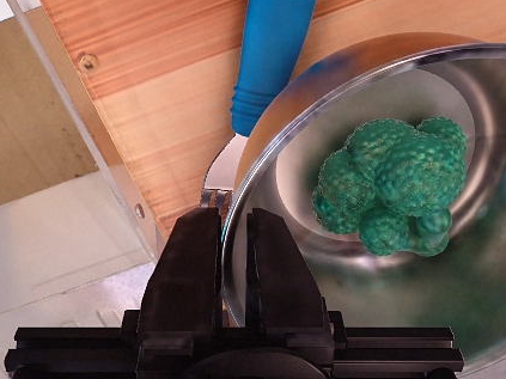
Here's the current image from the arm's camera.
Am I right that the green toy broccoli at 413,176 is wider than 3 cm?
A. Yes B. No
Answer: A.
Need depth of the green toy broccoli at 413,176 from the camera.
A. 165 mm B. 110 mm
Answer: A.
